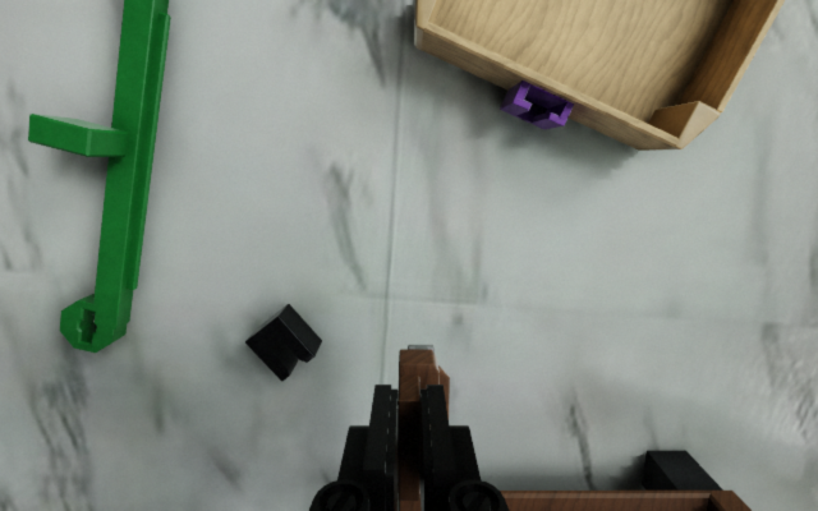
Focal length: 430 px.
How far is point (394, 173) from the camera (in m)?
0.224
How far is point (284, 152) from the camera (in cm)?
22.1
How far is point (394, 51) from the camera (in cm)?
21.1
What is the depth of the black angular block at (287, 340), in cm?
21.9
